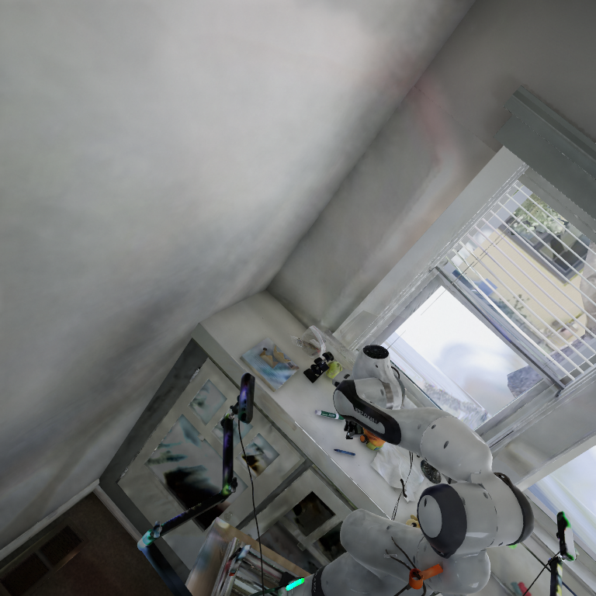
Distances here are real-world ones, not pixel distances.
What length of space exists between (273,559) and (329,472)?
292 millimetres

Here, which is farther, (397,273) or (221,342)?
(397,273)

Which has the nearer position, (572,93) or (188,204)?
(188,204)

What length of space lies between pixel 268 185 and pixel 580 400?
1211 mm

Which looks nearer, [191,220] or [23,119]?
[23,119]

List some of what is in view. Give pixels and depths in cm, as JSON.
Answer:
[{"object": "plastic bag", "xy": [314, 341], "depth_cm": 173.1}, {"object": "black clamp", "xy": [317, 369], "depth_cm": 167.6}, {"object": "board book", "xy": [254, 361], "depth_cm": 155.3}]

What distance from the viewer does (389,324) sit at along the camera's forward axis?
179.8cm

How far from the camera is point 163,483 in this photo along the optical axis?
1884 millimetres

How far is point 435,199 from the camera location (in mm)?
1579

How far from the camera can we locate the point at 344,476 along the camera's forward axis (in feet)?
4.769

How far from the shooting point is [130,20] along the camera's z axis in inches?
20.99

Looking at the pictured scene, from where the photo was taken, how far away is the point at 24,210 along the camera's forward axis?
61.3 centimetres

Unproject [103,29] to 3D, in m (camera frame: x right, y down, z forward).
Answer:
(-0.212, -0.293, 0.515)

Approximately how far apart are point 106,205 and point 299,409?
3.262 ft

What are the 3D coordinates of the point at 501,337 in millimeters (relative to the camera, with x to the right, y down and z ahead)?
(704, 135, 1629)

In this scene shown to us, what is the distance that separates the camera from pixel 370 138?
157.5 cm

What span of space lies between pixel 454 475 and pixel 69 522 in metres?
1.704

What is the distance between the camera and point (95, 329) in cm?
101.0
